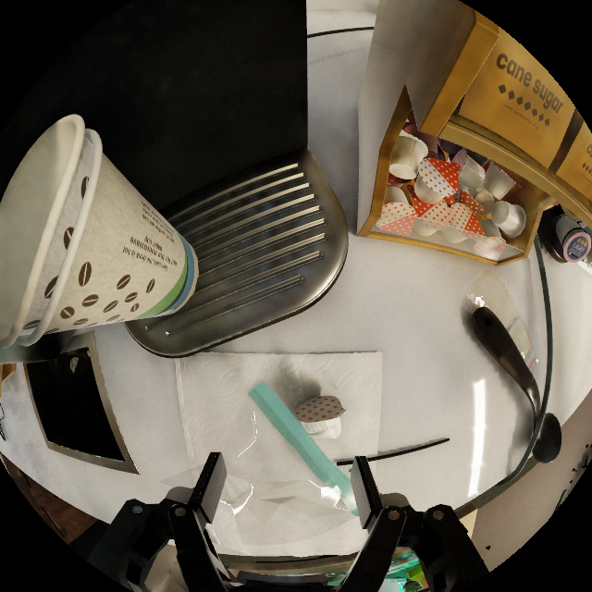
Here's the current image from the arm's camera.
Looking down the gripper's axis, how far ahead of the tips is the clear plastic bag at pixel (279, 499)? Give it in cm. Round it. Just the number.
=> 2
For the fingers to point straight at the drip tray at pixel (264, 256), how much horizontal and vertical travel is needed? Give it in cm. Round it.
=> left 2 and up 11
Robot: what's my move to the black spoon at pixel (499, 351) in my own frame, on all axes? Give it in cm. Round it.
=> right 20, up 3 and forward 5
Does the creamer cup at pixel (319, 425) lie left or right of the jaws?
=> right
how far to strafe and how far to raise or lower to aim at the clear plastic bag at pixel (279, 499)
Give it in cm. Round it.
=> left 1 and down 9
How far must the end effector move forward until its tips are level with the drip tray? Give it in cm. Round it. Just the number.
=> 6
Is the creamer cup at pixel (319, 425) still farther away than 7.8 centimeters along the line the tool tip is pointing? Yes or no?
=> no
